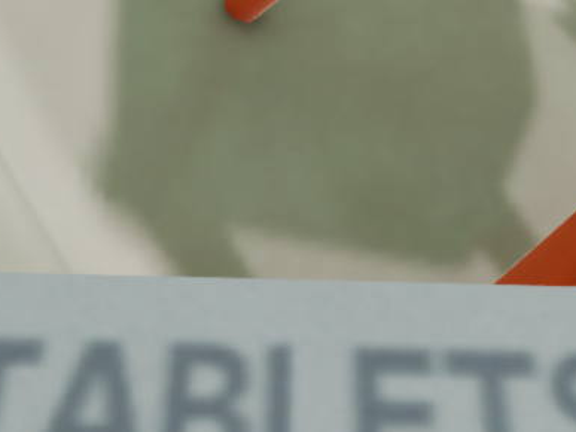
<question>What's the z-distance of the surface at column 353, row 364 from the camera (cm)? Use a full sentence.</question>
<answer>In camera coordinates, the surface at column 353, row 364 has a depth of 9.2 cm.</answer>
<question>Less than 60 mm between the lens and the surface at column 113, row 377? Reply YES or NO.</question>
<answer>NO</answer>
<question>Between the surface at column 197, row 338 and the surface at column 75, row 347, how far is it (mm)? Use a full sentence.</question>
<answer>The actual distance between the surface at column 75, row 347 and the surface at column 197, row 338 is close to 9 mm.</answer>
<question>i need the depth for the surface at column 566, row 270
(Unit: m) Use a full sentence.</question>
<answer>From where the picture was taken, the surface at column 566, row 270 is about 0.565 m away.</answer>
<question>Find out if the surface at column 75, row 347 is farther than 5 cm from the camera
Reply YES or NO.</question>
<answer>YES</answer>
